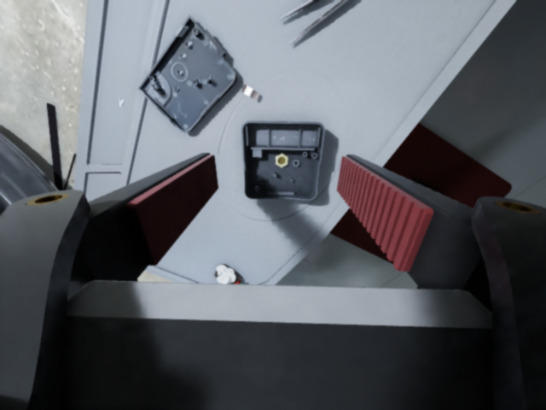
nearer item, the point at 467,157 vs the black plastic back cover @ 202,82	The black plastic back cover @ 202,82.
the black plastic back cover @ 202,82 → the steel tweezers @ 312,26 length	7.7 cm.
the steel tweezers @ 312,26 z-depth	11.5 cm.
distant one of the dark grey plastic housing @ 281,165, the point at 278,345	The dark grey plastic housing @ 281,165.
closer to camera (the point at 119,213 vs the point at 160,110)	The point at 119,213.
lens-to-point at 230,218 distance	17.9 cm.
sensor-to-point at 316,155 distance	13.6 cm.
